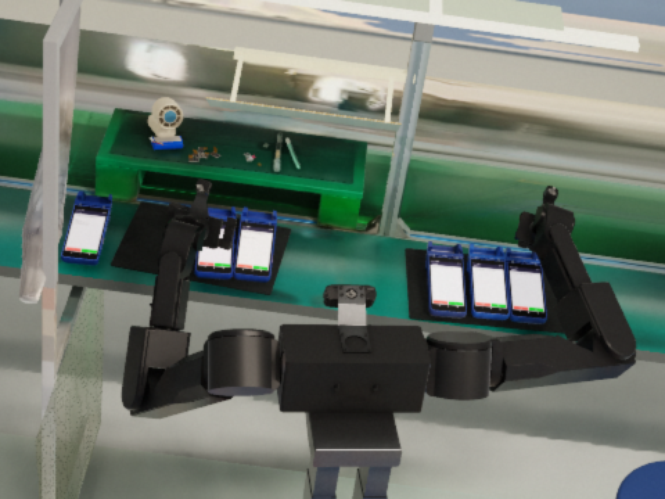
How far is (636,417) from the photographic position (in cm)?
404.2

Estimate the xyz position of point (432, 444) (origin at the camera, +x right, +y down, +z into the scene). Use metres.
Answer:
(0.264, 0.511, 3.860)

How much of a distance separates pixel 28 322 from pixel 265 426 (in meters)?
0.754

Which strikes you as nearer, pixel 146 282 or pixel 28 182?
pixel 146 282

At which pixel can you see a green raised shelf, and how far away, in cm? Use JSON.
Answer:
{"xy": [340, 201], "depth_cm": 333.5}

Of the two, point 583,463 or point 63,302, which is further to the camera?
point 63,302

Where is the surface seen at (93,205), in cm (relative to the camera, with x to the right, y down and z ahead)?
(-52.7, -9.6, 324.6)

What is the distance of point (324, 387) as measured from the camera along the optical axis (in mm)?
2606

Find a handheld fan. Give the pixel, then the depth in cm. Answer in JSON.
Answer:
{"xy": [161, 115], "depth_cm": 331.4}

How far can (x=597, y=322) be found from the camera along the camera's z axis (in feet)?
9.354

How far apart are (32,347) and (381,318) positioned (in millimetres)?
1266

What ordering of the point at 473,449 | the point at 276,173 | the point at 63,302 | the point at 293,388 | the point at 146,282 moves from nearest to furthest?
the point at 293,388 < the point at 146,282 < the point at 276,173 < the point at 473,449 < the point at 63,302

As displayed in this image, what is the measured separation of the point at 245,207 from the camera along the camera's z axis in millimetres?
3412

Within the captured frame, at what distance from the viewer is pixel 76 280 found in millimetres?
3128

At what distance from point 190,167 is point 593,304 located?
3.257 ft

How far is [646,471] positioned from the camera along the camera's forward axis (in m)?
3.171

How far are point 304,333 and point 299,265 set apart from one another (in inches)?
24.43

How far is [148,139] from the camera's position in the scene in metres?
3.404

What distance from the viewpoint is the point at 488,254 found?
10.854 feet
